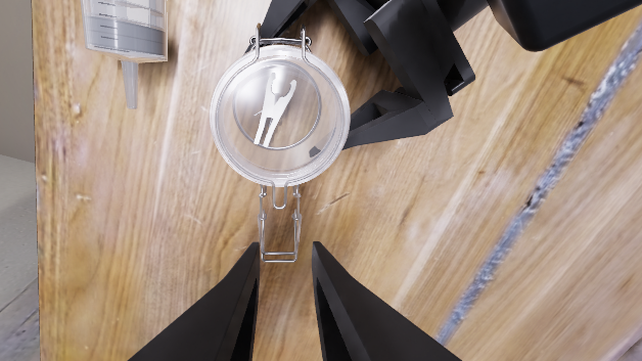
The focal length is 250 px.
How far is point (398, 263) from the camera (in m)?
0.275
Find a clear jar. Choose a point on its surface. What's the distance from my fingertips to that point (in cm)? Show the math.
Where the fingertips would meet: pixel (286, 254), depth ≈ 11.2 cm
Clear jar: pixel (256, 109), depth ≈ 12.7 cm
Forward = object depth − fingertip depth = 12.7 − 11.2 = 1.5 cm
Right of the fingertips ≈ -1.5 cm
Down from the fingertips ≈ -6.8 cm
Distance = √(forward² + right² + down²) = √(1.5² + (-1.5)² + (-6.8)²) = 7.1 cm
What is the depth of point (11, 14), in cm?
92.5
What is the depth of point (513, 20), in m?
0.064
